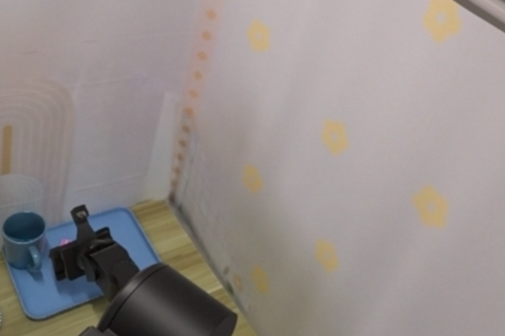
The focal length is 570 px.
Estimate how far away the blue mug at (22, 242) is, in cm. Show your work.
Actual size ≈ 12.4 cm
Edge pixels: (18, 270), (27, 210)
Size in the image = sqrt((27 - 18)^2 + (270 - 210)^2) = 61 px
Depth = focal length * actual size / size in the image = 570 * 12.4 / 61 = 115.9 cm
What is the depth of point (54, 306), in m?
1.155
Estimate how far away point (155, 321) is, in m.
0.565
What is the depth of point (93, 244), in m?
1.103
